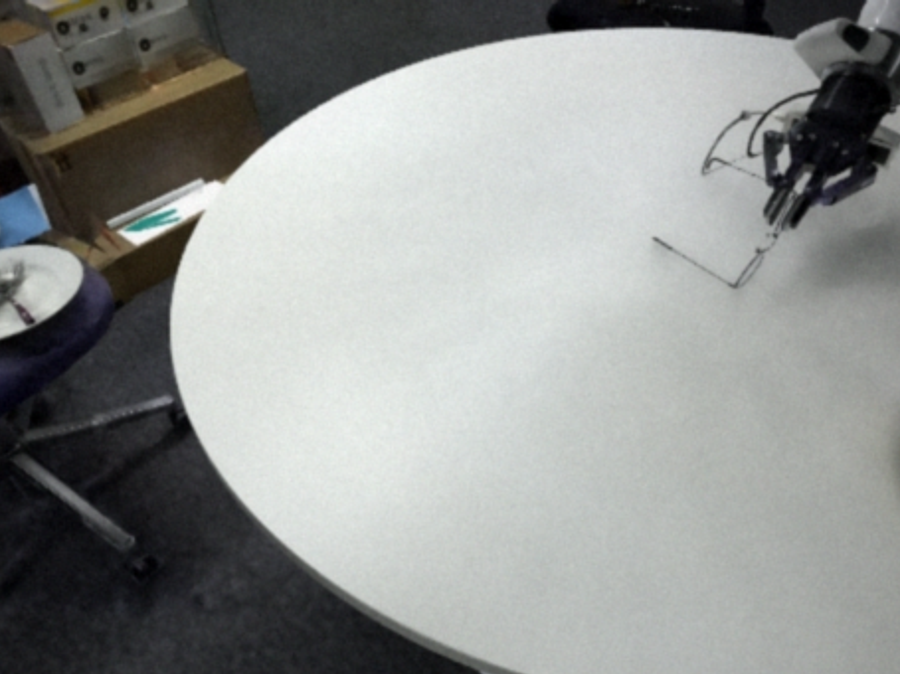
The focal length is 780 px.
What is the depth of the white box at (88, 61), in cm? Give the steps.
Real size: about 18.1 cm
Endpoints: (65, 70), (132, 46)
Apparent size = sqrt((132 - 65)^2 + (70 - 46)^2) = 71 px
Distance = focal length * real size / apparent size = 780 * 18.1 / 71 = 198.8 cm
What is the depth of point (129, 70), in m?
2.088
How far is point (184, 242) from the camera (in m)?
2.165
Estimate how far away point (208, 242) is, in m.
1.012
